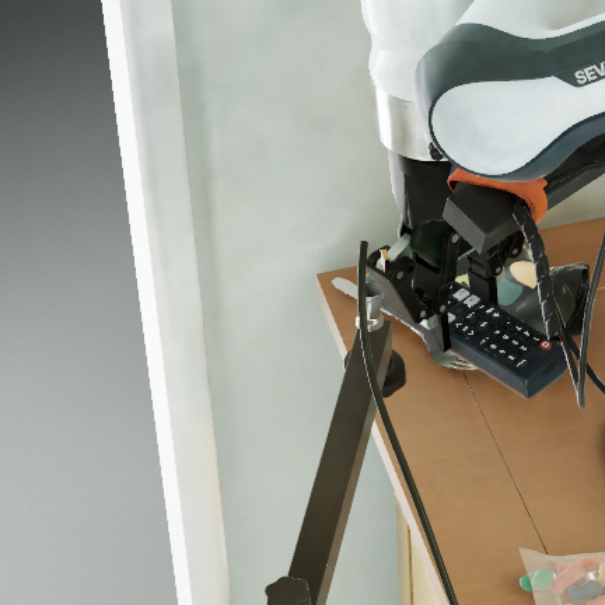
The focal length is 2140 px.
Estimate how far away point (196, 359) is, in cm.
182.3
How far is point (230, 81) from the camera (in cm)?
165.2
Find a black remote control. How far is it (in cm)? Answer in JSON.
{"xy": [530, 364], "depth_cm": 146.6}
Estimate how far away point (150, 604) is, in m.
2.652
